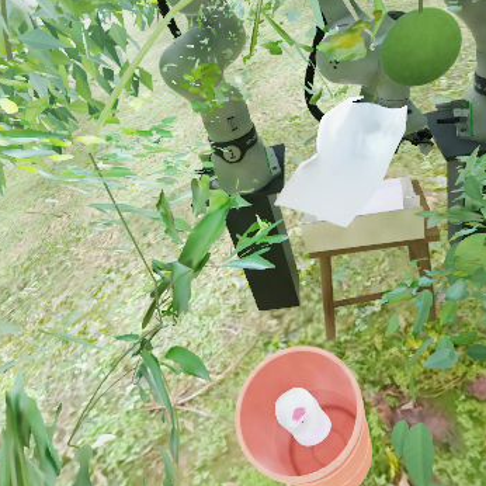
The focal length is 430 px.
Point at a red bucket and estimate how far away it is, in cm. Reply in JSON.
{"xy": [308, 368], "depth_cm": 103.7}
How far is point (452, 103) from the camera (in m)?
1.023
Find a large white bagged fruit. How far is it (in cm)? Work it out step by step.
Position in the image: (353, 159)
Opposite edges: (315, 216), (377, 105)
Apparent span = sqrt((377 - 315)^2 + (216 - 105)^2) = 127 px
Real span: about 13.4 cm
Depth = focal length * real span / apparent span = 430 * 13.4 / 127 = 45.4 cm
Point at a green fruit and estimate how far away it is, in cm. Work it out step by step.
Position in the image: (436, 49)
Opposite edges: (394, 21), (445, 73)
Apparent span = sqrt((445 - 394)^2 + (73 - 21)^2) = 73 px
Real span: about 6.5 cm
Depth = focal length * real span / apparent span = 430 * 6.5 / 73 = 38.3 cm
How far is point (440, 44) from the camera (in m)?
0.372
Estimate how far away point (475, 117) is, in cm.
95.6
